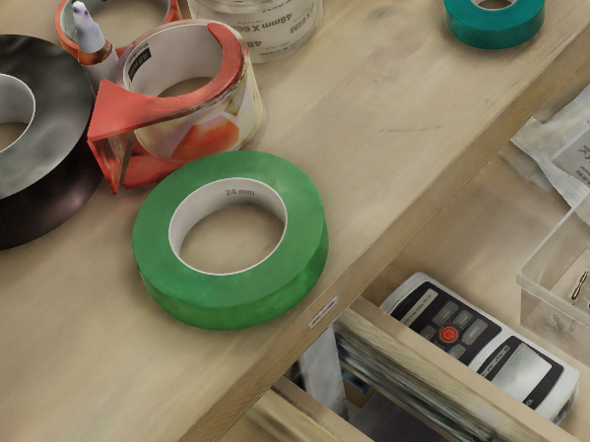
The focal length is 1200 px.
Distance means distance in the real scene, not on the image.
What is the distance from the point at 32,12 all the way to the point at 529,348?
0.45 m

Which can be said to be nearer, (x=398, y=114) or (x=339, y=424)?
(x=339, y=424)

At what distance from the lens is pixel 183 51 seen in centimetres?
83.2

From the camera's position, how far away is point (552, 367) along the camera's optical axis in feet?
2.66

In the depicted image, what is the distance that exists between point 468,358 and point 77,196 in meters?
0.29

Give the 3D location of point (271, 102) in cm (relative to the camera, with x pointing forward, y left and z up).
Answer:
(83.3, 1.6, 8.2)

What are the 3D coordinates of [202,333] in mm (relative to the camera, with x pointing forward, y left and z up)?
(725, 56, -68)

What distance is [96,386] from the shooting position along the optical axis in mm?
713

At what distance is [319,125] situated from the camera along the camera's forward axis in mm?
814

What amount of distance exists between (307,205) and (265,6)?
161 millimetres

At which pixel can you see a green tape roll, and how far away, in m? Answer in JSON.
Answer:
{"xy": [242, 300], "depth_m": 0.703}

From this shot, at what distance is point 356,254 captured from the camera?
2.445ft

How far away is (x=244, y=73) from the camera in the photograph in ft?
2.55

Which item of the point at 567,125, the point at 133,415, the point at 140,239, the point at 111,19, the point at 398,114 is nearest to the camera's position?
the point at 133,415

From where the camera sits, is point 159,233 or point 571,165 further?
point 571,165

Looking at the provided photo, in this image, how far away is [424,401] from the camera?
0.80 metres

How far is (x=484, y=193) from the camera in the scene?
0.95 metres

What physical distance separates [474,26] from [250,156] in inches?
7.31
